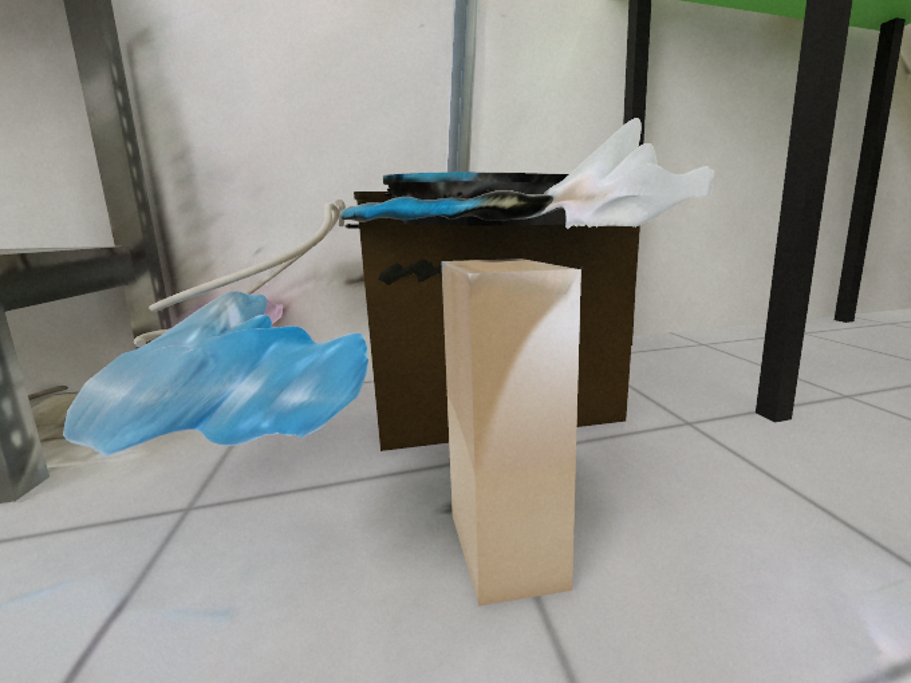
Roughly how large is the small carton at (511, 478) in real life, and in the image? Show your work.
Real size ≈ 24.6 cm
Opposite edges: (511, 258), (511, 600)
Size in the image = 600 − 258 = 342 px
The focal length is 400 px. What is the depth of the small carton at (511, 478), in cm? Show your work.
Distance = focal length × real size / size in the image = 400 × 24.6 / 342 = 28.8 cm
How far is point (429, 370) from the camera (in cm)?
48.1
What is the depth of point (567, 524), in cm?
28.6
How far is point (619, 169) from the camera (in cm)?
30.6
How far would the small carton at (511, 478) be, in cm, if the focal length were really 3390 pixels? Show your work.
Distance = focal length × real size / size in the image = 3390 × 24.6 / 342 = 243.8 cm
